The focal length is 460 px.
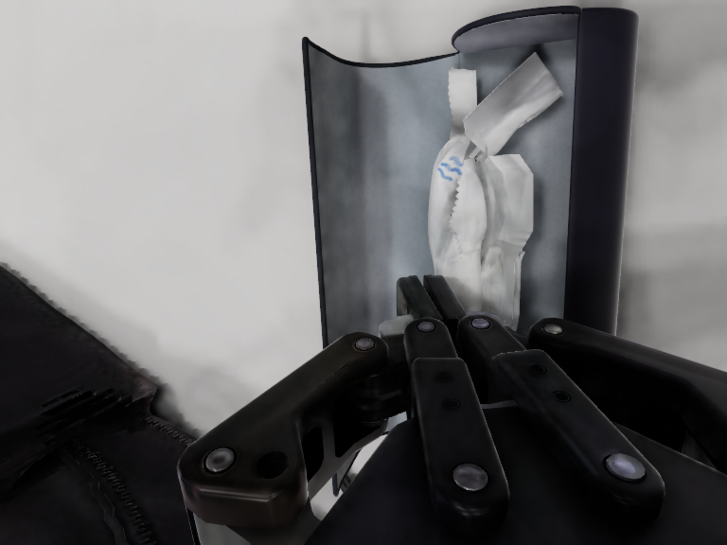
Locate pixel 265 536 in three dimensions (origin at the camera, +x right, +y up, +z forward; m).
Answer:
(-0.017, -0.045, 0.078)

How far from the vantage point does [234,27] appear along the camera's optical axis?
216 mm

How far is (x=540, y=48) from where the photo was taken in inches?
6.27

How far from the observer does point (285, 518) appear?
7.9cm

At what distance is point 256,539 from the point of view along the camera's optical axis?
3.05 inches

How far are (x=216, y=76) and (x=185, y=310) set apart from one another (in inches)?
5.20

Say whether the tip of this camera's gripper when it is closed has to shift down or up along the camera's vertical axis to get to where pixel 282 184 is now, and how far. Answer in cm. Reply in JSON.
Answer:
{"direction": "up", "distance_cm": 5.2}

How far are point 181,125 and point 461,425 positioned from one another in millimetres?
222

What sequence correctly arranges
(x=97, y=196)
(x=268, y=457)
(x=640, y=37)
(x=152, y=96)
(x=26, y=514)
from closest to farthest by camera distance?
1. (x=268, y=457)
2. (x=640, y=37)
3. (x=26, y=514)
4. (x=152, y=96)
5. (x=97, y=196)

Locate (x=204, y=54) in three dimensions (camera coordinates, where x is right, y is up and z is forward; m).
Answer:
(-0.078, 0.108, 0.226)

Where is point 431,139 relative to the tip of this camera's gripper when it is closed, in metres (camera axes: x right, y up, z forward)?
(0.006, 0.063, 0.009)

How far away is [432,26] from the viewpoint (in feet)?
0.58

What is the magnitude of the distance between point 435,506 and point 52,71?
32.7 cm

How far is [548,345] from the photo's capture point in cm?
12.0

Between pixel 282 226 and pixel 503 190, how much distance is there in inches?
4.32

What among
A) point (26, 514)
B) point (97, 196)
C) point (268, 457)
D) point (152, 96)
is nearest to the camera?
point (268, 457)

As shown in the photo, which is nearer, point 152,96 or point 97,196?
point 152,96

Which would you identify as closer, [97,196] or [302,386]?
[302,386]

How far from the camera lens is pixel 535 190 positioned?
170mm

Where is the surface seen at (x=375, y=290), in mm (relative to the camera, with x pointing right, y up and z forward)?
(5, -8, 200)

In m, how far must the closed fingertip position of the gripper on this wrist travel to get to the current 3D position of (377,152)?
0.06

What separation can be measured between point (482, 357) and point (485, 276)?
6.8 centimetres

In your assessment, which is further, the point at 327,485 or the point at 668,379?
the point at 327,485

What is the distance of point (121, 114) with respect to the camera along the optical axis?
0.26m

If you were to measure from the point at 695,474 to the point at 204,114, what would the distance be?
0.24 metres

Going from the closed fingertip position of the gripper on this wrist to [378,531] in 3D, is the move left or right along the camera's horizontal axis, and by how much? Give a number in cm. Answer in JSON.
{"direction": "left", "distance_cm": 1.9}

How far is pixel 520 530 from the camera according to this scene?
71mm
